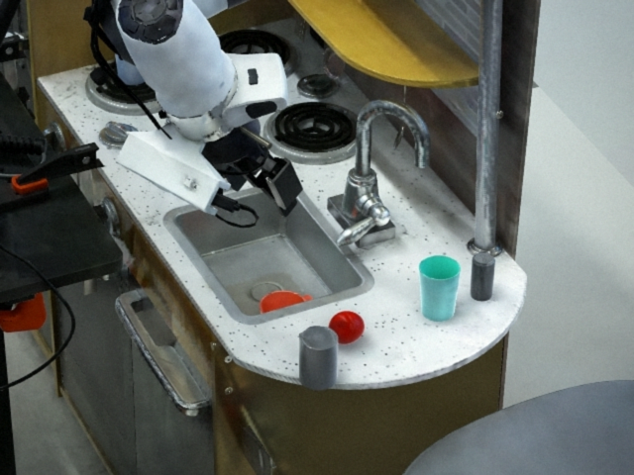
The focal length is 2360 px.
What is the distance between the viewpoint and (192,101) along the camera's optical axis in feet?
7.820

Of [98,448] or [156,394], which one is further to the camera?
[98,448]

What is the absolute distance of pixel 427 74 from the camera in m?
2.730

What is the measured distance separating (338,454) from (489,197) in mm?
380

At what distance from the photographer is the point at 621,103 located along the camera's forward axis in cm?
415.8

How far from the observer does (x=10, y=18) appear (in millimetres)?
2177

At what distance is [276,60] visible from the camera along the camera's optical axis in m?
2.436

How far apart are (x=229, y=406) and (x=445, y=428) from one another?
1.084ft

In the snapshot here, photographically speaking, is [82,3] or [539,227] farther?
[539,227]

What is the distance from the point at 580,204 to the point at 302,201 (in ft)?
3.506

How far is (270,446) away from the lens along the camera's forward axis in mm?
2858

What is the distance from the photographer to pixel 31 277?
2587 millimetres

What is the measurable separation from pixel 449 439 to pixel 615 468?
0.635 feet

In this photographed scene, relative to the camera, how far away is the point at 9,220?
2672mm

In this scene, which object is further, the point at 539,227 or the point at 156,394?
the point at 539,227

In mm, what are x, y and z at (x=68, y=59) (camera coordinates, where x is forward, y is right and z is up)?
(3172, -334, 239)

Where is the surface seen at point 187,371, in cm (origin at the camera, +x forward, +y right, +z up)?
(287.7, -15.8, -16.4)
